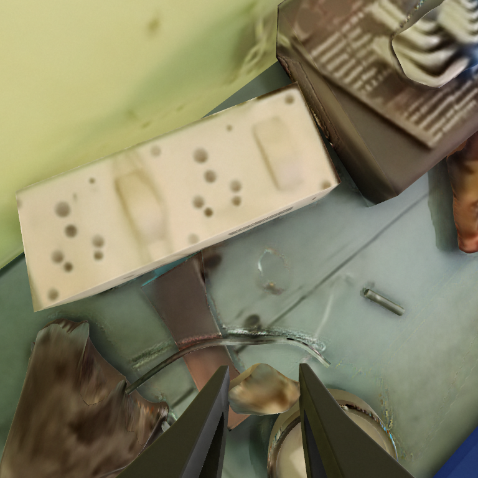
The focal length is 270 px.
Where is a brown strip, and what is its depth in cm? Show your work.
Pixel: (173, 298)
Opposite edges: (170, 269), (212, 339)
Apparent size = √((212 − 170)² + (339 − 269)²) = 82 px
True size ≈ 6.5 cm
Depth = focal length × true size / apparent size = 270 × 6.5 / 82 = 21.4 cm
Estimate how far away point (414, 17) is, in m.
0.182
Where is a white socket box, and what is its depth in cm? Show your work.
Pixel: (66, 231)
Opposite edges: (25, 254), (322, 139)
Apparent size = √((322 − 25)² + (254 − 139)²) = 318 px
True size ≈ 19.5 cm
Depth = focal length × true size / apparent size = 270 × 19.5 / 318 = 16.6 cm
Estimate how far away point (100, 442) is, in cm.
17.4
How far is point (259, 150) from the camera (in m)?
0.171
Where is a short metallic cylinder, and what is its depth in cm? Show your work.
Pixel: (378, 299)
Opposite edges: (364, 291), (403, 313)
Apparent size = √((403 − 364)² + (313 − 291)²) = 45 px
True size ≈ 3.4 cm
Depth = focal length × true size / apparent size = 270 × 3.4 / 45 = 20.4 cm
